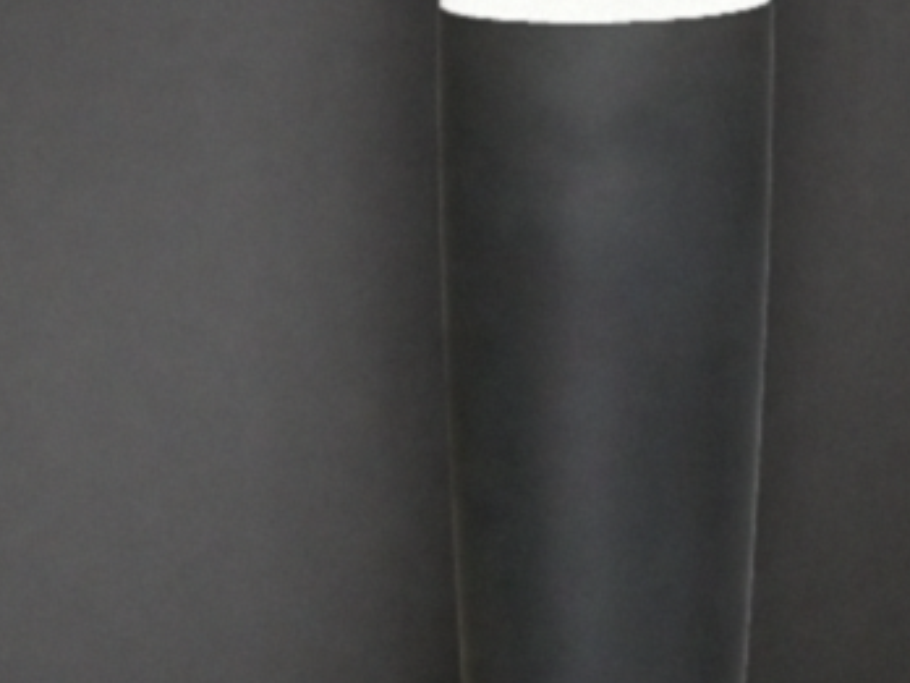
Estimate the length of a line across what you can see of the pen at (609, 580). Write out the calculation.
Real size ≈ 1.0 cm
Opposite edges: (455, 580), (749, 580)
Apparent size = 749 - 455 = 294 px
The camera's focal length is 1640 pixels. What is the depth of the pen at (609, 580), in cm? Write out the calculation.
Depth = focal length × real size / apparent size = 1640 × 1.0 / 294 = 5.6 cm
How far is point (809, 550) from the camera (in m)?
0.09
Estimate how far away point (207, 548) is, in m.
0.09
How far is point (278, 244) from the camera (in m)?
0.08
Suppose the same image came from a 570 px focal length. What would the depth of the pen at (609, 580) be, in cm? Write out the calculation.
Depth = focal length × real size / apparent size = 570 × 1.0 / 294 = 1.9 cm
